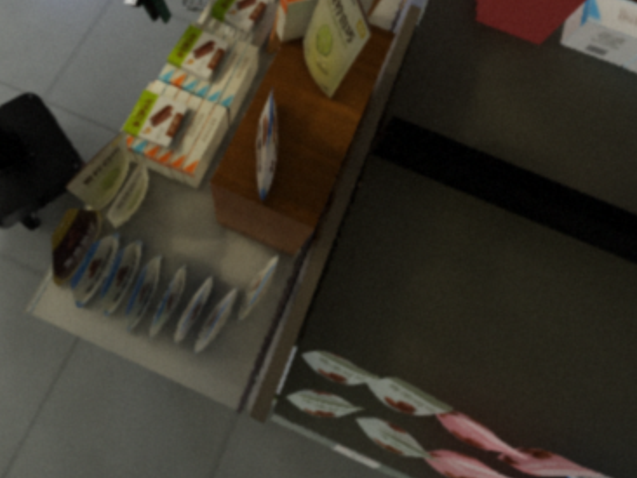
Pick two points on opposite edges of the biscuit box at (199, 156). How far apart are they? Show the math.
Real size: about 18.5 cm
Edge pixels: (186, 184), (225, 107)
Size in pixels = sqrt((225 - 186)^2 + (184 - 107)^2) = 86 px
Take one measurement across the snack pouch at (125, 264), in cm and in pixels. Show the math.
Real size: about 14.6 cm
Edge pixels: (102, 310), (138, 240)
Size in pixels = sqrt((138 - 102)^2 + (310 - 240)^2) = 79 px
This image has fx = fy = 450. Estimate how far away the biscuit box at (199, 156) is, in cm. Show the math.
Depth = focal length * real size / size in pixels = 450 * 18.5 / 86 = 96.8 cm
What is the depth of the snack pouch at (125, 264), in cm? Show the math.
Depth = focal length * real size / size in pixels = 450 * 14.6 / 79 = 83.2 cm
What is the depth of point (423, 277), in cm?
97.5
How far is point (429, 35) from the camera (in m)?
1.18
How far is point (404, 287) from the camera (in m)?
0.96
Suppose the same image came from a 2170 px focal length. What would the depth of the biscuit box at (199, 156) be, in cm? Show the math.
Depth = focal length * real size / size in pixels = 2170 * 18.5 / 86 = 466.8 cm
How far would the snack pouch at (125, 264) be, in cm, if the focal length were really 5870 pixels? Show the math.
Depth = focal length * real size / size in pixels = 5870 * 14.6 / 79 = 1084.8 cm
